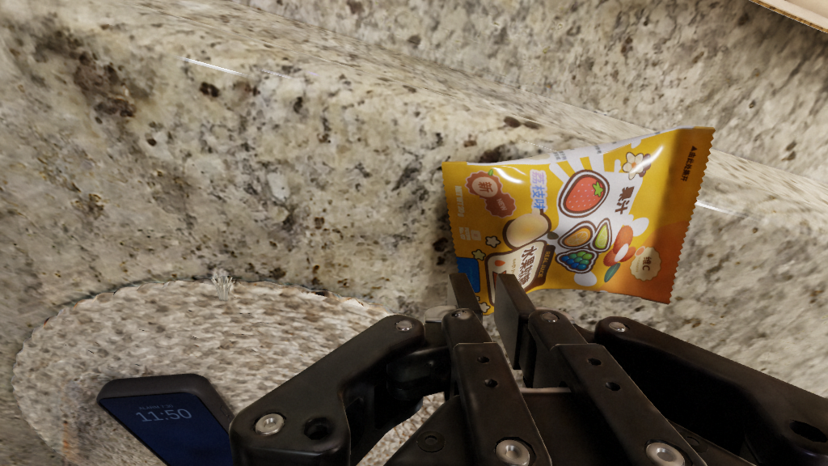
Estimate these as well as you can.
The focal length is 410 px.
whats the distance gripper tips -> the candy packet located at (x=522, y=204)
about 44 mm
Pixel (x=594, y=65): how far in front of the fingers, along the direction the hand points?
about 135 mm
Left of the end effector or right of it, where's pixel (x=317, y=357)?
left
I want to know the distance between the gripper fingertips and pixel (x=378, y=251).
about 68 mm
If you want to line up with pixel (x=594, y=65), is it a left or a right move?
right
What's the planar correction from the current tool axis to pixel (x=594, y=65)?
right: 96 mm, up: 107 mm
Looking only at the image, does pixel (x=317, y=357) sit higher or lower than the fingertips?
lower
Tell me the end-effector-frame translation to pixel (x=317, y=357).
left: 90 mm, down: 79 mm, forward: 81 mm
